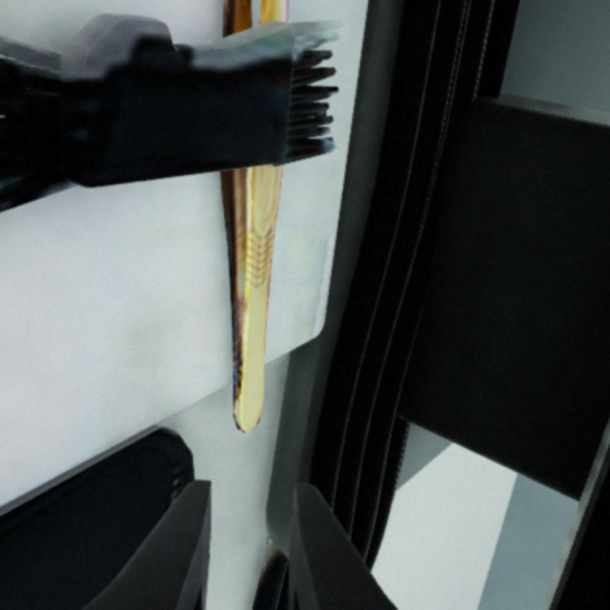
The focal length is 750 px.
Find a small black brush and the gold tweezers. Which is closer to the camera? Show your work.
Small black brush: at (214, 97), depth ≈ 7.9 cm
Gold tweezers: at (260, 197), depth ≈ 10.1 cm
Depths: 7.9 < 10.1
Closer: small black brush
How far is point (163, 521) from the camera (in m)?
0.095
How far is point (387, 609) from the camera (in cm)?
7.6
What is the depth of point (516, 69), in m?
0.172
